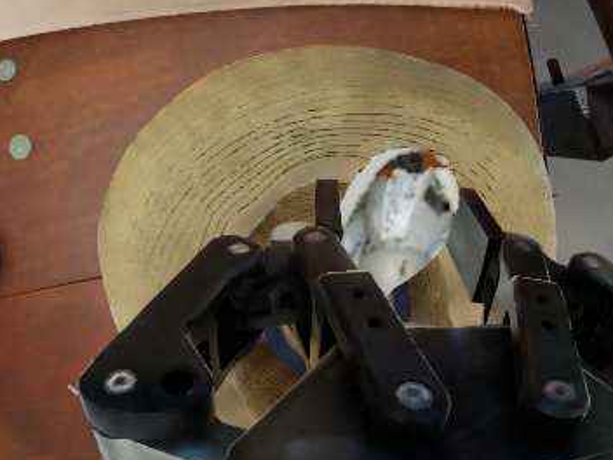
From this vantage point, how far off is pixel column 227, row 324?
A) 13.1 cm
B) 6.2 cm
A
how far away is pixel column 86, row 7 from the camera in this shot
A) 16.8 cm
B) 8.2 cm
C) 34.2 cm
C
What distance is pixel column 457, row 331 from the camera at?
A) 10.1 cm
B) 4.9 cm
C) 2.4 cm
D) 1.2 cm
A
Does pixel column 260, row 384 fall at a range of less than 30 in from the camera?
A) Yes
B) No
A
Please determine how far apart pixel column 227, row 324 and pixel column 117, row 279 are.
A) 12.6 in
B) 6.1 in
B
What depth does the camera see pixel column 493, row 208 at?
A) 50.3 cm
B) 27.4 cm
B
